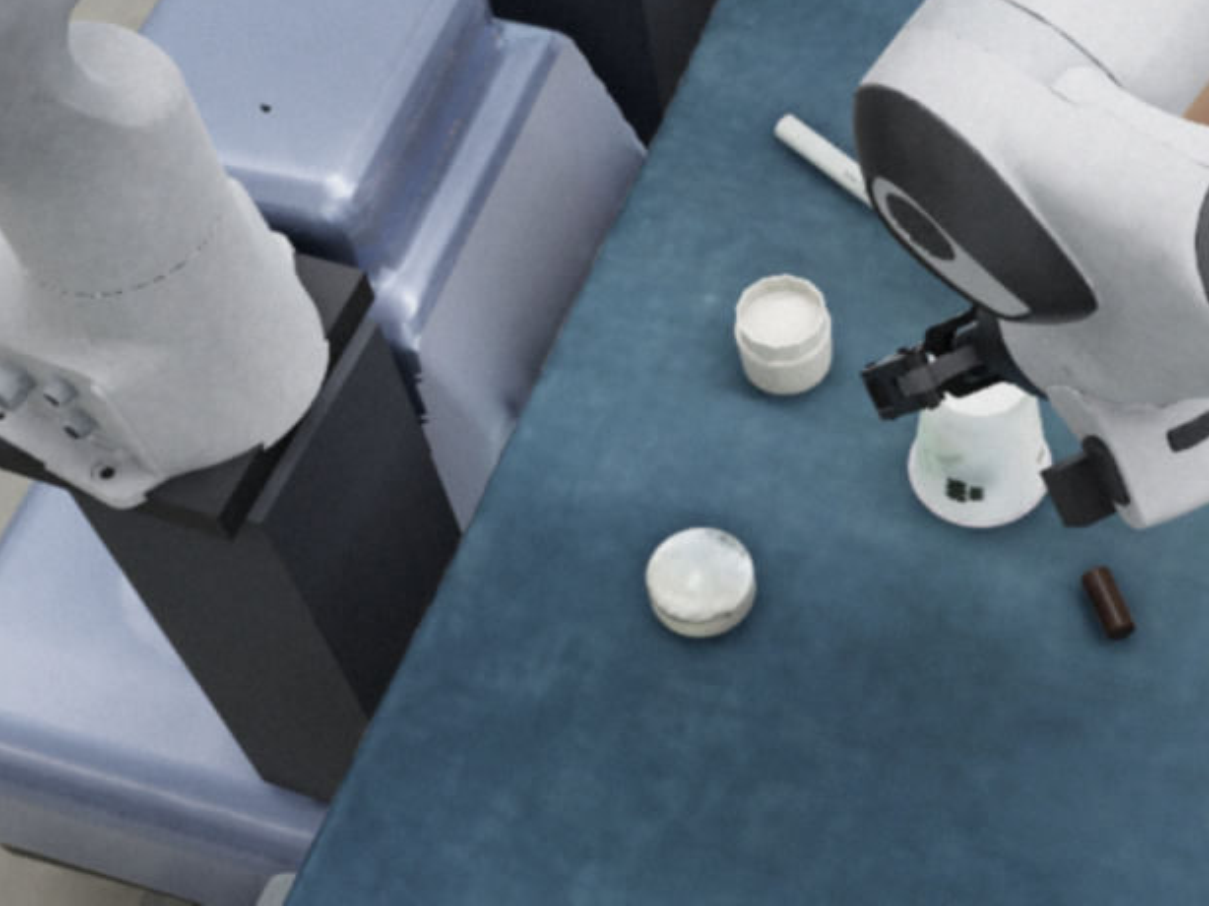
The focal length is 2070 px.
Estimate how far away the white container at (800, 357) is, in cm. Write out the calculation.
Real size ~ 6.3 cm
Edges: (782, 275), (782, 393)
Size in the image = 393 - 275 = 118 px
Distance = focal length * real size / size in the image = 2070 * 6.3 / 118 = 110.5 cm
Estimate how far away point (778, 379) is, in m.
1.105
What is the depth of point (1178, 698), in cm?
99.2
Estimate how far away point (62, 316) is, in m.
1.031
